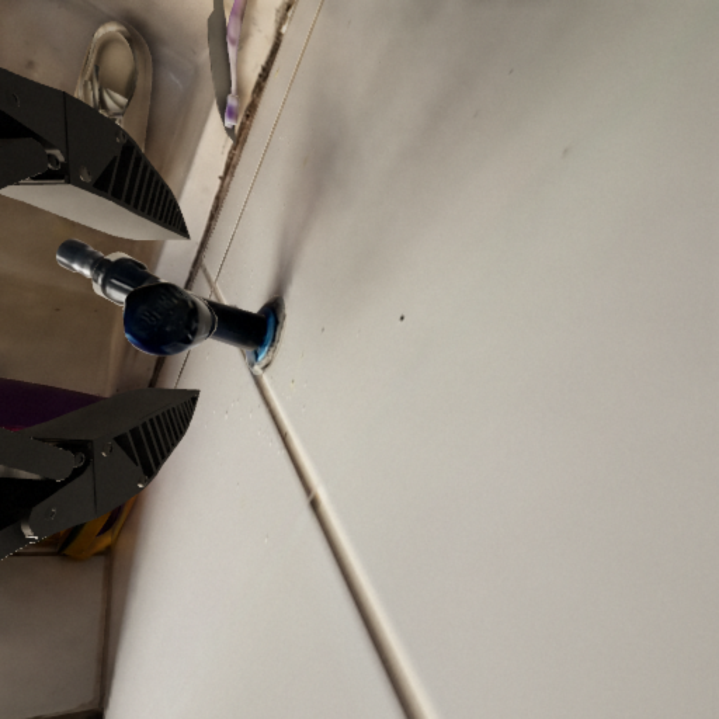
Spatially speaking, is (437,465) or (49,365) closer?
(437,465)

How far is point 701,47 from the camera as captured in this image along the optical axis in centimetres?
8.3

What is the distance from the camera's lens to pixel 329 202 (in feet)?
0.70

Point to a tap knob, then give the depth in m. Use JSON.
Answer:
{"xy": [176, 316], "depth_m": 0.160}

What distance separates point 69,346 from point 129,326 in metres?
0.53

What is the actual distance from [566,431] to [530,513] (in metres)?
0.02

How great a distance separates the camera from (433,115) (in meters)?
0.15

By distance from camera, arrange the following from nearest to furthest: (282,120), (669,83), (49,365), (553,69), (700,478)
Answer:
(700,478), (669,83), (553,69), (282,120), (49,365)

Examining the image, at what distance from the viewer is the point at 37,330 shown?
577 mm

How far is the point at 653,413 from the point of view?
7.4 centimetres

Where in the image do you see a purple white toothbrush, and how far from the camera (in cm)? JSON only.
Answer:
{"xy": [232, 24], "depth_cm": 37.2}

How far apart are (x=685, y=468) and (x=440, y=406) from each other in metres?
0.06

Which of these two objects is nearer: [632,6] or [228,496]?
[632,6]

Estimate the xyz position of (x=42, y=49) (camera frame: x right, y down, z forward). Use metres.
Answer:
(-0.407, -0.398, 0.536)

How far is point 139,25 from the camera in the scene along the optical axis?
0.56m

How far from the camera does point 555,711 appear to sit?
0.07 metres

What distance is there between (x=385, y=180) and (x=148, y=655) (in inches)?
12.41

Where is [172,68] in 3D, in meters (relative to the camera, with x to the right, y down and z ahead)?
(-0.267, -0.415, 0.595)

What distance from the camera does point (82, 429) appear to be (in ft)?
0.40
